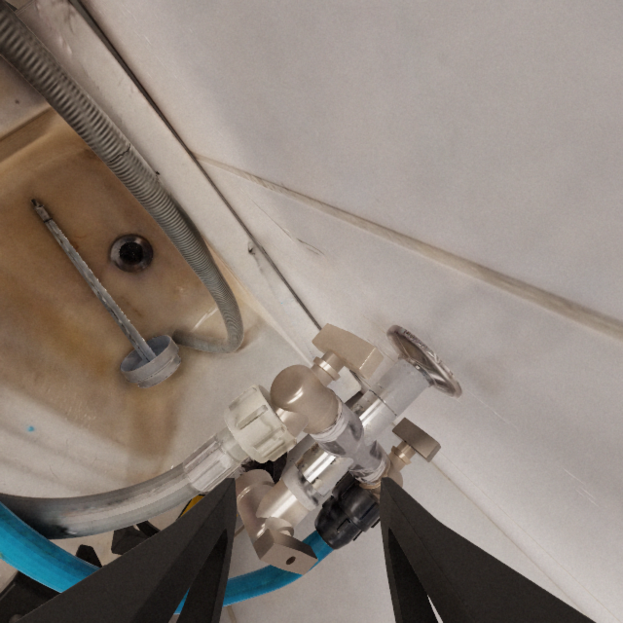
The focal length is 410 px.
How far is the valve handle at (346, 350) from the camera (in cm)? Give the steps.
Real size ≈ 1.4 cm
Endpoints: (340, 361), (356, 335)
Apparent size = sqrt((356 - 340)^2 + (361 - 335)^2) = 31 px
Depth = focal length * real size / apparent size = 410 * 1.4 / 31 = 18.5 cm
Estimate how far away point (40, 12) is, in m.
0.287
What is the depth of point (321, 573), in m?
0.571
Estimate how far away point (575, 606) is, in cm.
43.1
